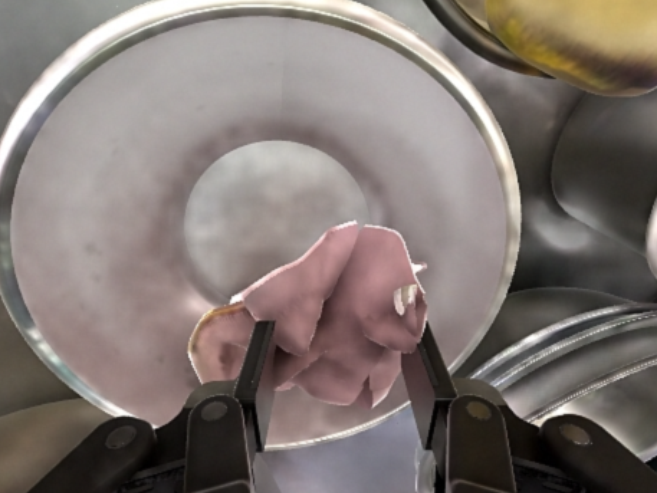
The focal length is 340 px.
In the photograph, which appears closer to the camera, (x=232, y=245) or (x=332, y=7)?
(x=332, y=7)

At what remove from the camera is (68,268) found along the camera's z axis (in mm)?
158

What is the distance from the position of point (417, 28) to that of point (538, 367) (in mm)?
192

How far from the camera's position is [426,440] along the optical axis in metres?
0.085

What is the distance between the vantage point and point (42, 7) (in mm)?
167

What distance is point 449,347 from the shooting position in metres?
0.197

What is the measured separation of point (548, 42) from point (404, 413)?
1.058ft

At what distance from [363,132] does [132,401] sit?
19.2cm

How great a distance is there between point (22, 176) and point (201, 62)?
7.5 centimetres

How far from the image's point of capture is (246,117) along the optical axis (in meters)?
0.188

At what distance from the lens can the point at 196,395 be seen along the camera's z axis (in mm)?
84

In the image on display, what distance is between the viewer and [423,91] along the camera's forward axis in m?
0.140

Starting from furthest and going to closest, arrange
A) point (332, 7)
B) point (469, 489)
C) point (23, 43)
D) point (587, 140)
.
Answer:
1. point (587, 140)
2. point (23, 43)
3. point (332, 7)
4. point (469, 489)

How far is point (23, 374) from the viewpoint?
240mm

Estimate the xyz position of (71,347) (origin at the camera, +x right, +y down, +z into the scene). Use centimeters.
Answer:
(-12.2, 5.1, 15.6)

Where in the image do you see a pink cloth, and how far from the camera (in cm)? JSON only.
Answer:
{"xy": [351, 324], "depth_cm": 12.3}

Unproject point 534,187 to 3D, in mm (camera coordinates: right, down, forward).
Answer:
(144, -36, 244)

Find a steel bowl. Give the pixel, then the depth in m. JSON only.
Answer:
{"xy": [590, 331], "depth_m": 0.174}

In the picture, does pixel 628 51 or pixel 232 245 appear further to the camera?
pixel 232 245
